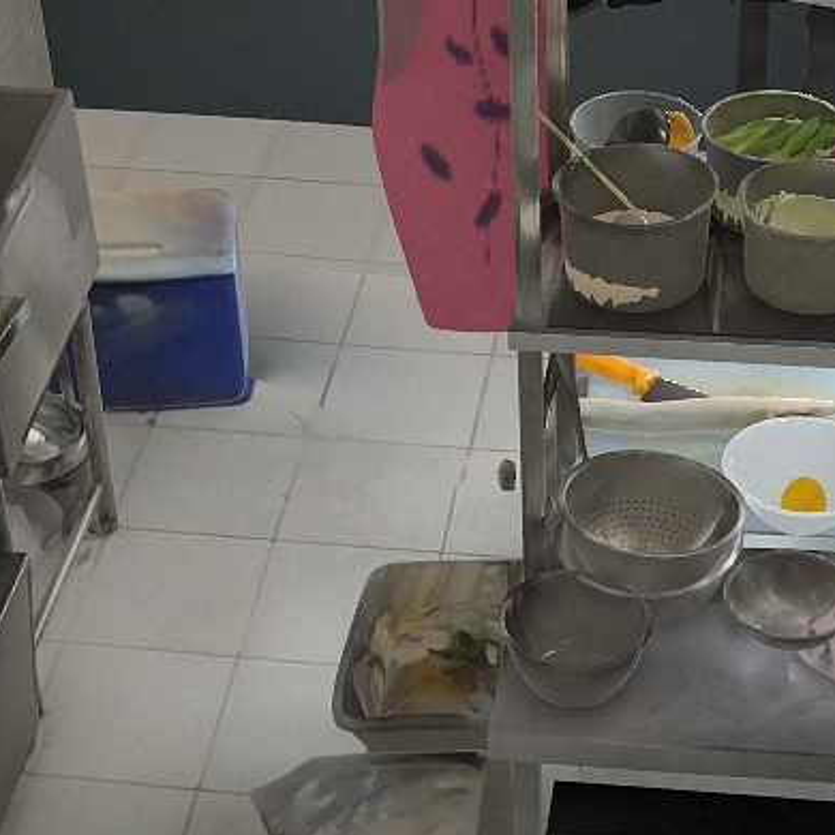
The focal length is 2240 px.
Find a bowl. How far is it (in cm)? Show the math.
Location: (596, 649)
Endpoints: (516, 664), (644, 600)
Span in the image = sqrt((644 - 516)^2 + (664 - 600)^2) = 143 px
Physical span: about 16.2 cm
Depth = focal length * physical span / span in the image = 2240 * 16.2 / 143 = 253.8 cm
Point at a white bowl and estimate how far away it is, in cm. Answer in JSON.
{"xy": [761, 448], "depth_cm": 269.4}
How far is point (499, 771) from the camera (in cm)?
296.3
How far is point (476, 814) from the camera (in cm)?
278.0
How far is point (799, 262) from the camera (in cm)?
226.5
